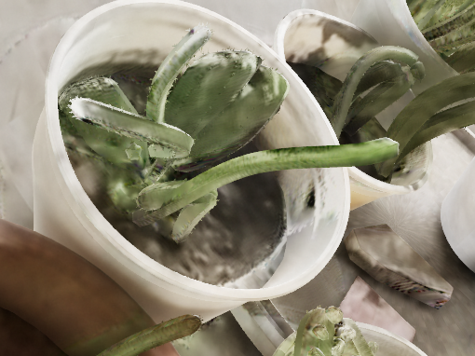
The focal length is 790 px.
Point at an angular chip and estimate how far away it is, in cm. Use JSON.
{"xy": [389, 260], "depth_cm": 45.2}
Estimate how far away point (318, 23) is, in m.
0.420
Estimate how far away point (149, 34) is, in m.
0.336
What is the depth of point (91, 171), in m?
0.314
